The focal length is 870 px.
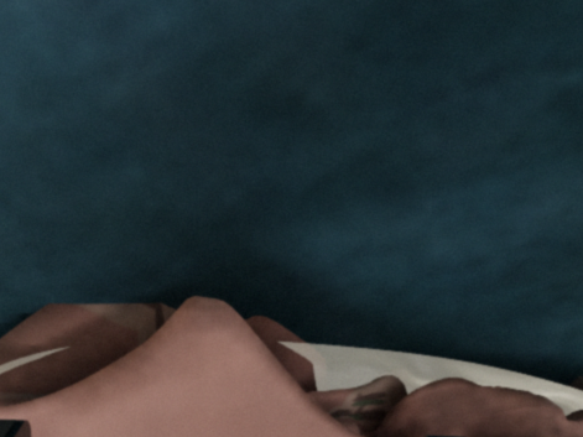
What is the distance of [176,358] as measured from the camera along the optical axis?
6.53 inches

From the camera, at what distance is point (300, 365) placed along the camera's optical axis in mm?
199

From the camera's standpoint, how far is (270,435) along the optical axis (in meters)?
0.17

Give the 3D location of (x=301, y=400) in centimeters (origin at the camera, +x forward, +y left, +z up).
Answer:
(16.8, -0.2, -3.6)

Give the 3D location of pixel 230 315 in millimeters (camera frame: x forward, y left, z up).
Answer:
(163, 12, -18)

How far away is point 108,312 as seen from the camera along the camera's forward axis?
7.33 inches

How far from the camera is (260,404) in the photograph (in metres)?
0.17

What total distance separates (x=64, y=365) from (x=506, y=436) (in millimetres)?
100

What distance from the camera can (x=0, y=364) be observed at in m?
0.18

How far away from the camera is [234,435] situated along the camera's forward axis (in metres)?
0.17

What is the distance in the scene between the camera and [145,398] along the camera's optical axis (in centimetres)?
16.7

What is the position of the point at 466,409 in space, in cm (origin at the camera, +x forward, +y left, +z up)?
(19.9, -3.9, -4.4)

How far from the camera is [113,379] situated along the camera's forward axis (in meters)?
0.17
